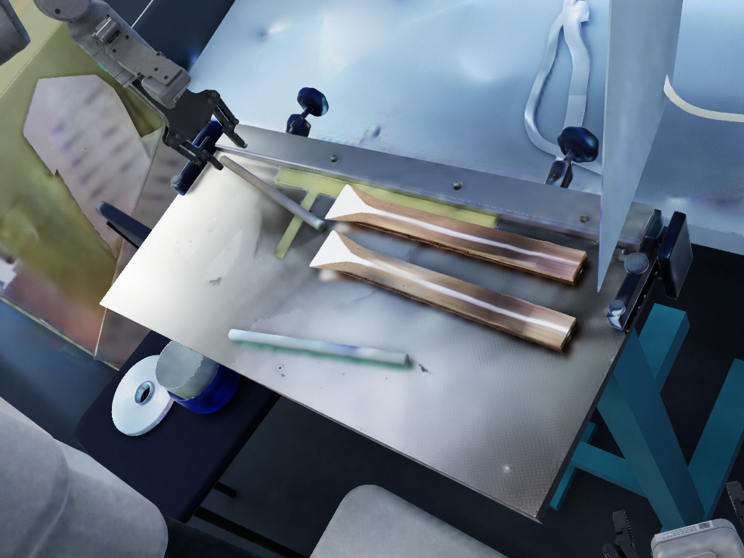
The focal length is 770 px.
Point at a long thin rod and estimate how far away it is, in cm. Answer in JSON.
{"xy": [247, 177], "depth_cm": 101.7}
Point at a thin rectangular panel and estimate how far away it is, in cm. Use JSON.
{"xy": [631, 120], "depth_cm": 52.5}
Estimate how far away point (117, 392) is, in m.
1.47
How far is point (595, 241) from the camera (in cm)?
75.0
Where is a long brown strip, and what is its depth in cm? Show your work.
Location: (477, 246)
Edge pixels: (452, 250), (461, 220)
Span in pixels = √((461 − 452)² + (250 − 220)²) = 31 px
True span ≈ 3.3 cm
Distance = focal length × true span / span in pixels = 770 × 3.3 / 31 = 82.0 cm
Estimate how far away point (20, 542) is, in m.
0.51
